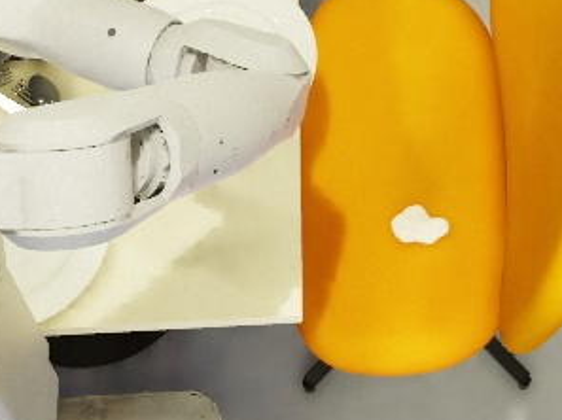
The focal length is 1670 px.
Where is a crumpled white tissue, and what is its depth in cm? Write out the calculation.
Pixel: (411, 220)
Edge pixels: (392, 221), (448, 226)
Size in pixels = √((448 - 392)² + (226 - 221)²) = 56 px
Actual size ≈ 8.4 cm
Depth = focal length · actual size / size in pixels = 1670 · 8.4 / 56 = 250.5 cm
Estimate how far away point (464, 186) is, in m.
2.543
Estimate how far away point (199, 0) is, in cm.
233.5
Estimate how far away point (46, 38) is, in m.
1.908
